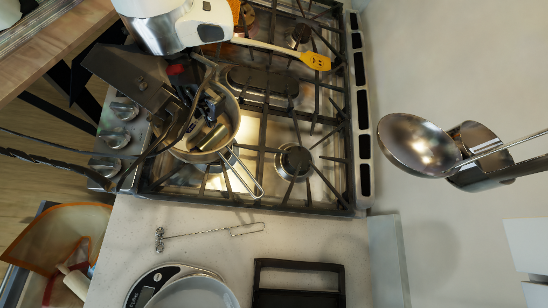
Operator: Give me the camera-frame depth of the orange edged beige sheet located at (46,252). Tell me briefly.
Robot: 0.893 metres, roughly.
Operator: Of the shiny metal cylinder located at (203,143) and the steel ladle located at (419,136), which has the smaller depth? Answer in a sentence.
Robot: I'd say the steel ladle.
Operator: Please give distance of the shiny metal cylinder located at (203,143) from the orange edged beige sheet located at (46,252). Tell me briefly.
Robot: About 0.941 metres apart.
